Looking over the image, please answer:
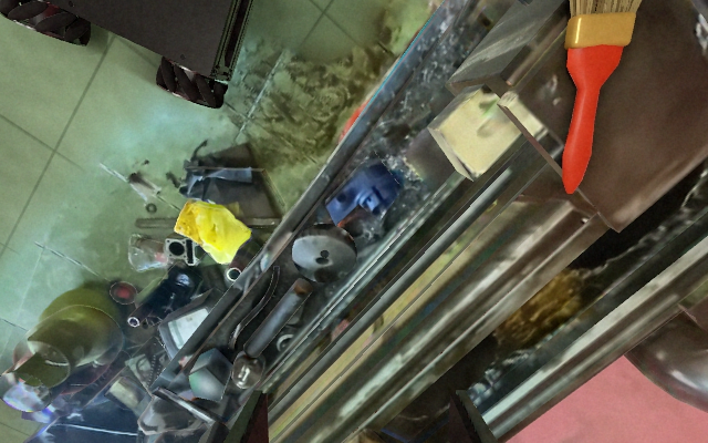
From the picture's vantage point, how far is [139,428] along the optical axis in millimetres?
1161

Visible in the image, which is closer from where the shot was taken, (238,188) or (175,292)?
(238,188)

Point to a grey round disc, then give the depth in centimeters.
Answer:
(306,260), 51.1 centimeters

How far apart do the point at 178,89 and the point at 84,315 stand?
0.85 m

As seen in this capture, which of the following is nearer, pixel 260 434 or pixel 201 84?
pixel 260 434

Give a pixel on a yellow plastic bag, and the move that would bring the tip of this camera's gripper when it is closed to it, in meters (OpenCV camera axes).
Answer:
[221, 224], offset (-0.395, -0.079, 0.822)

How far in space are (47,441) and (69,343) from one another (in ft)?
1.58

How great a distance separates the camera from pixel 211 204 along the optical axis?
3.183ft

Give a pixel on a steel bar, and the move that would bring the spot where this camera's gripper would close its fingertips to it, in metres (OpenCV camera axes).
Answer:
(253, 343), offset (-0.166, 0.112, 0.386)

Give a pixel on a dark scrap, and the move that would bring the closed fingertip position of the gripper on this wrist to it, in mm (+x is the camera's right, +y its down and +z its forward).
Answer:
[261,202], offset (-280, -145, 835)

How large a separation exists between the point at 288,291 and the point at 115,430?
1159 millimetres

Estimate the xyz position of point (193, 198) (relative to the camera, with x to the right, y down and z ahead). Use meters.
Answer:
(-0.475, -0.067, 0.962)

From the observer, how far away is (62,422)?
1.17m

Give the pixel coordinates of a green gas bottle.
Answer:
(55, 362)

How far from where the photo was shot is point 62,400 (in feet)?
4.02

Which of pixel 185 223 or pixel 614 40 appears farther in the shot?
pixel 185 223

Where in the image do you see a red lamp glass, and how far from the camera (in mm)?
(125, 291), 1103 mm

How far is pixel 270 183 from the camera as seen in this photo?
976 millimetres

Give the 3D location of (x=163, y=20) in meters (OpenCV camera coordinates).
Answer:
(-0.376, -0.396, 0.643)

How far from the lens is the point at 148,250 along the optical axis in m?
1.07

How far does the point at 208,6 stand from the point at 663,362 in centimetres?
86.5

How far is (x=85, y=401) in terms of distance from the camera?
1214 mm

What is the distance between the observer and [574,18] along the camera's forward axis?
20.2 centimetres
